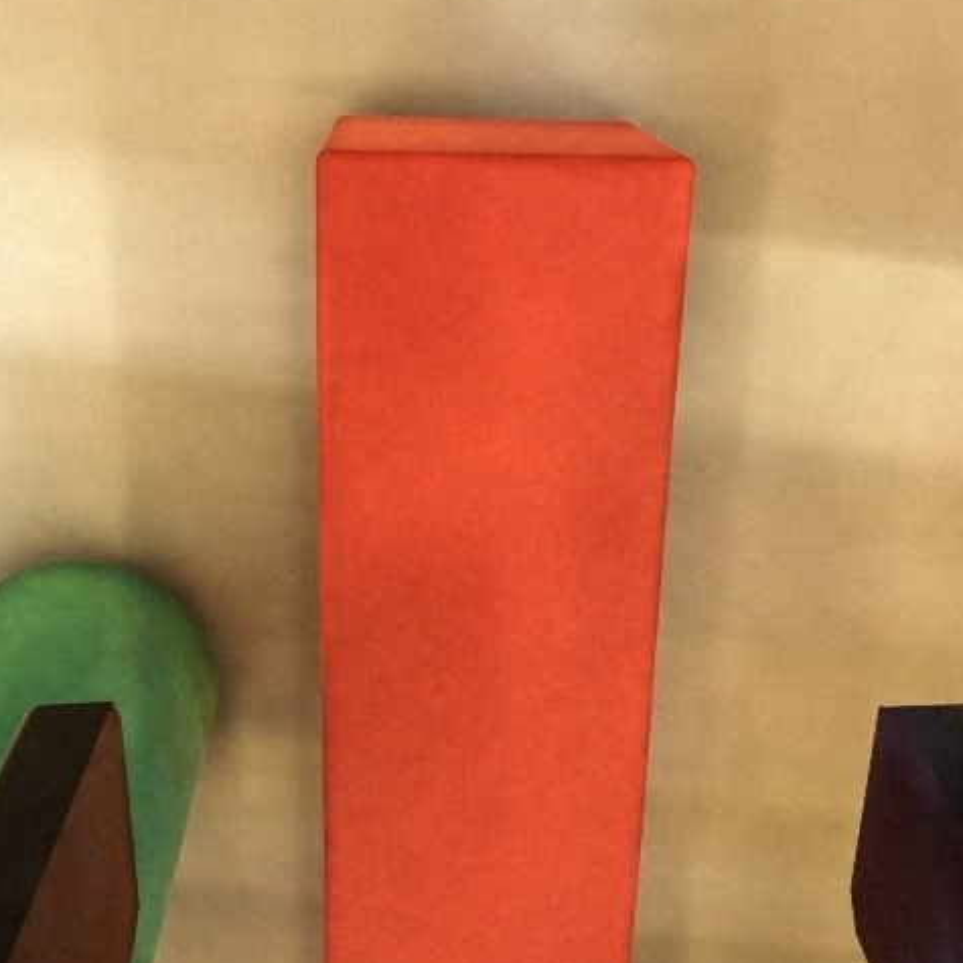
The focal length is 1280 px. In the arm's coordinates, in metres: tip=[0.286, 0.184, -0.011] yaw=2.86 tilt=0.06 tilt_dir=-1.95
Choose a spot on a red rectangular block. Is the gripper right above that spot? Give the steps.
Red rectangular block: at (552, 321)
Where the gripper would land: (471, 579)
Offset right in the picture ~ 0.007 m
Offset up in the picture ~ 0.027 m
Picture right, in the arm's axes = (cos(yaw), sin(yaw)) = (cos(2.86), sin(2.86)) = (-0.961, 0.278)
Picture up, in the arm's axes = (-sin(yaw), cos(yaw)) = (-0.278, -0.961)
Move = offset right * picture right + offset up * picture up = 0.007 * (-0.961, 0.278) + 0.027 * (-0.278, -0.961) = (-0.014, -0.024) m
Goal = tip + move = (0.286, 0.184) + (-0.014, -0.024) = (0.272, 0.160) m
Length of the move = sqrt((-0.014)**2 + (-0.024)**2) = 0.028 m
Lined up (within 0.02 m)? 0.028 >= 0.02, so no
